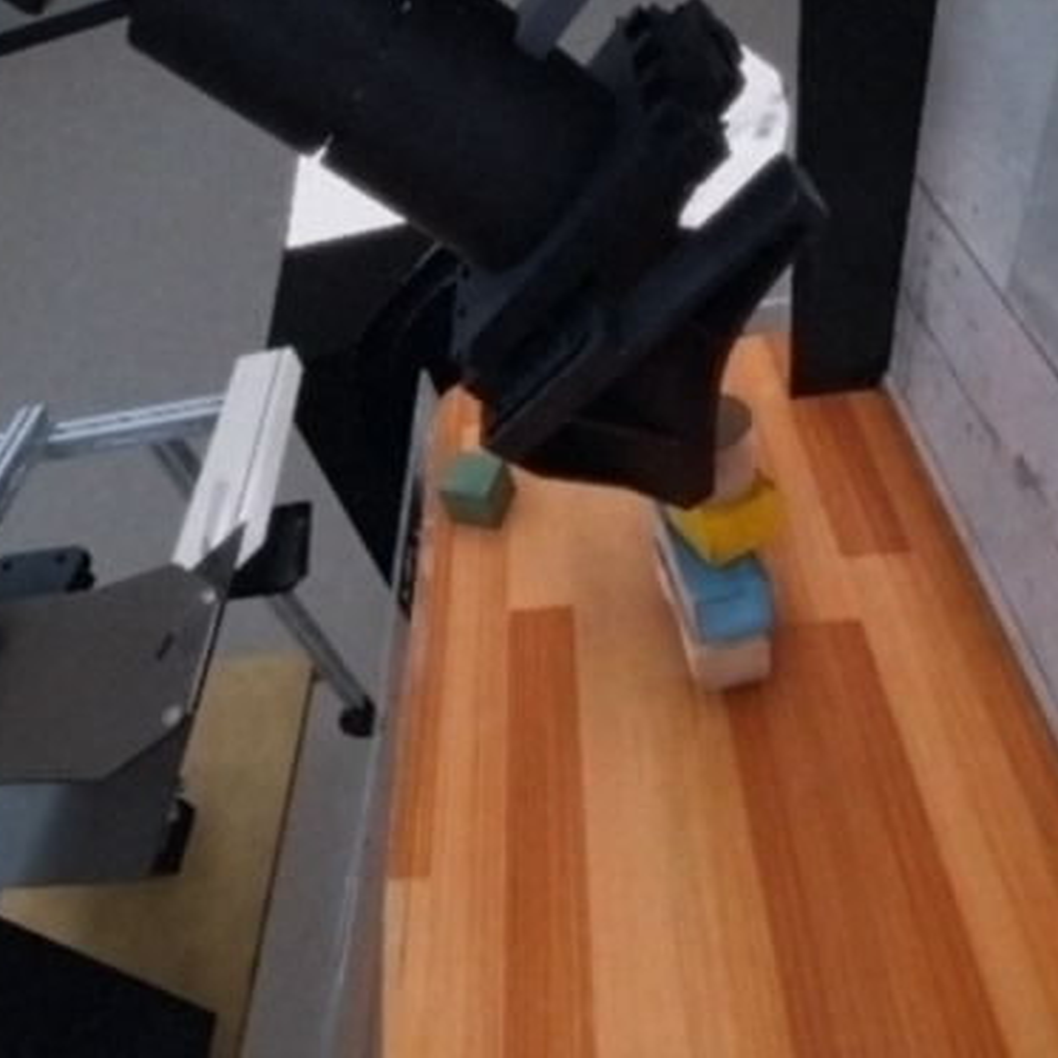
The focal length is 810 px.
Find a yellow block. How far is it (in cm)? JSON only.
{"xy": [704, 531], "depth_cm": 29.4}
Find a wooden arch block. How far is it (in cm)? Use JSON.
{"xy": [721, 667], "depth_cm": 32.2}
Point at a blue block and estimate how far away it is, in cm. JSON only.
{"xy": [727, 599], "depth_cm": 29.8}
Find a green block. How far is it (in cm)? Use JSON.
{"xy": [463, 494], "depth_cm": 41.2}
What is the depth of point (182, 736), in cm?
36.4
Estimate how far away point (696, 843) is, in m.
0.297
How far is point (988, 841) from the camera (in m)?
0.273
